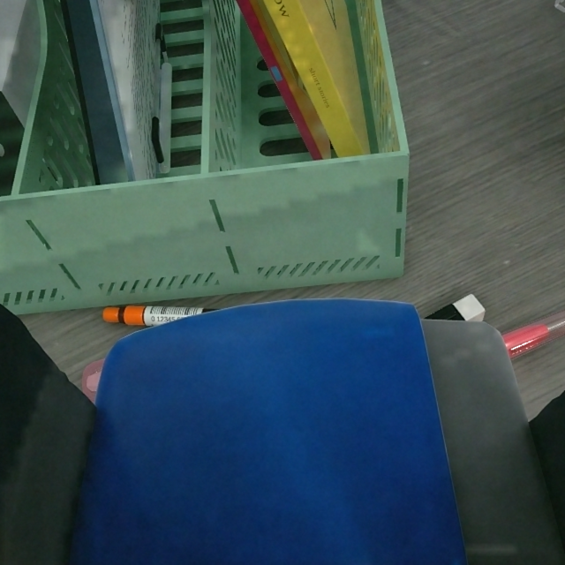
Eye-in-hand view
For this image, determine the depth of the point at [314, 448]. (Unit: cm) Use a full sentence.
The camera is separated from the point at [314, 448] by 7.3 centimeters.
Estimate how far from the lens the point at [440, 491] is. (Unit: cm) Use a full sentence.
The point at [440, 491] lies at roughly 7.1 centimeters from the camera.
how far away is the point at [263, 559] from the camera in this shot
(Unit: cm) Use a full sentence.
From the lens, the point at [263, 559] is about 6.6 centimeters away.
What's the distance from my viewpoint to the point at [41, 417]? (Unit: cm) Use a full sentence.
Along the camera's viewing axis, the point at [41, 417] is 6.3 centimeters out.
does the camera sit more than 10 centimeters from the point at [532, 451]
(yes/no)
no
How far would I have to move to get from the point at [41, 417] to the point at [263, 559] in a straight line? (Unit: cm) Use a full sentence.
The segment joining the point at [41, 417] and the point at [263, 559] has a length of 2.6 centimeters.
